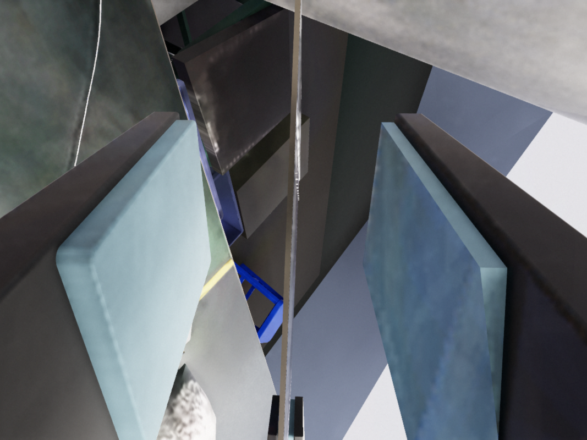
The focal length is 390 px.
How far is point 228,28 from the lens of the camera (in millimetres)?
689

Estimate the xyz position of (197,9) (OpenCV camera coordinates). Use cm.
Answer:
(-30.4, -66.5, 121.5)

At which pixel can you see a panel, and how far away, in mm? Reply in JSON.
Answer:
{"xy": [283, 430], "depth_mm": 79}

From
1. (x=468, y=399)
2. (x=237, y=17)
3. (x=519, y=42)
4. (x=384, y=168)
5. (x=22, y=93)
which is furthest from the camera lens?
(x=237, y=17)

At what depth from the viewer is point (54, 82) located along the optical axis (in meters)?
0.220

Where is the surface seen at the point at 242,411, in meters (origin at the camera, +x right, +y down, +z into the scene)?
(-0.166, 0.619, 1.252)

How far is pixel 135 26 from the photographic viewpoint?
0.246 metres

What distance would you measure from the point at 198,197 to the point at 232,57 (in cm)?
70.1

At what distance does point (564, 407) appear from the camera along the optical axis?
24 mm

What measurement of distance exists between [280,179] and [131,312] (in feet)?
6.070

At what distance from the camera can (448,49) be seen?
0.215 metres

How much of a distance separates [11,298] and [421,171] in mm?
41

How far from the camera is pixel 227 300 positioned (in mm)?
632

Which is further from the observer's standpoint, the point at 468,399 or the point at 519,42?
the point at 519,42

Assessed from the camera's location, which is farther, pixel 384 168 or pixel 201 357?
pixel 201 357

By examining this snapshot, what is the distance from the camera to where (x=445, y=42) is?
0.690 ft

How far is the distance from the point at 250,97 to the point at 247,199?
91.1 cm

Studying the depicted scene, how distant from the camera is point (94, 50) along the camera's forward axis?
0.757ft
